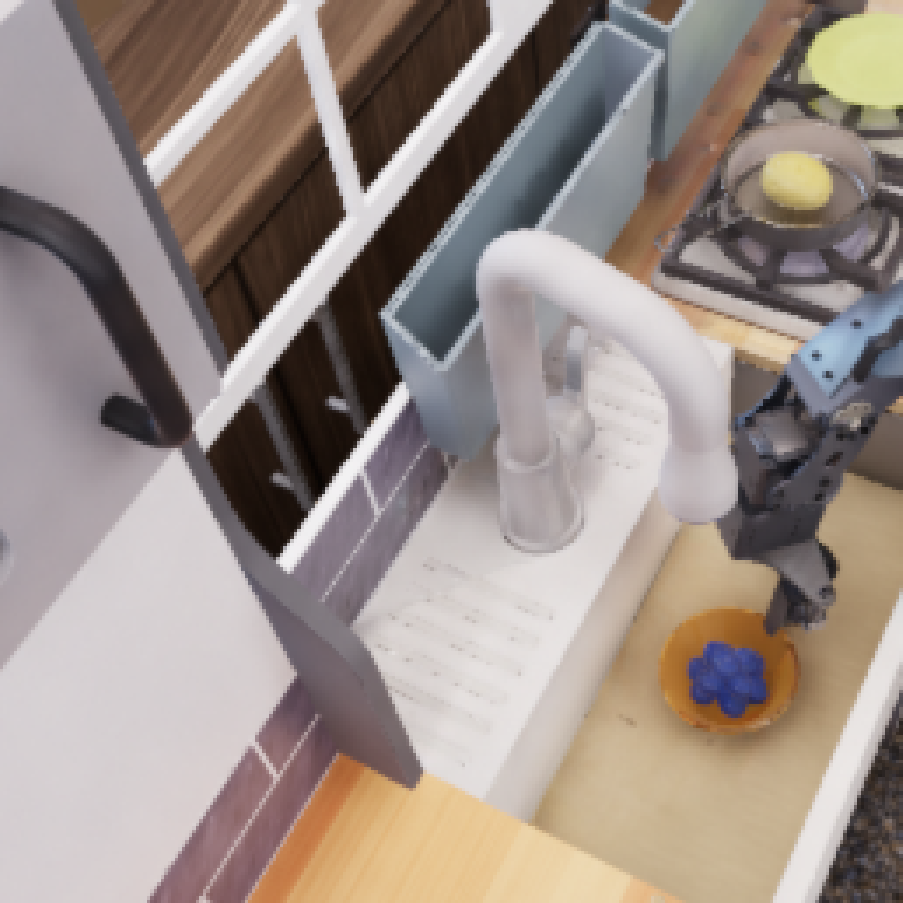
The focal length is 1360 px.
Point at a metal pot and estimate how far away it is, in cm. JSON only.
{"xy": [824, 225], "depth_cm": 81.0}
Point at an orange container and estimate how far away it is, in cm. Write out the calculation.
Location: (677, 694)
Edge pixels: (668, 700), (790, 640)
Span in the image = sqrt((790 - 668)^2 + (700 - 640)^2) = 136 px
Physical span: about 8.0 cm
Depth = focal length * physical span / span in the image = 1360 * 8.0 / 136 = 80.0 cm
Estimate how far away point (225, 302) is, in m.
0.796
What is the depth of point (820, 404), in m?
0.597
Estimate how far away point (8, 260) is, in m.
0.321
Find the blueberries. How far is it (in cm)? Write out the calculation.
Location: (722, 677)
Edge pixels: (686, 669), (766, 688)
Span in the image = sqrt((766 - 686)^2 + (688 - 669)^2) = 82 px
Physical span: about 4.7 cm
Depth = focal length * physical span / span in the image = 1360 * 4.7 / 82 = 78.0 cm
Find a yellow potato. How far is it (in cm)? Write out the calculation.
Location: (789, 180)
Edge pixels: (763, 172), (832, 189)
Span in the image = sqrt((832 - 763)^2 + (189 - 172)^2) = 71 px
Physical span: about 4.4 cm
Depth = focal length * physical span / span in the image = 1360 * 4.4 / 71 = 84.3 cm
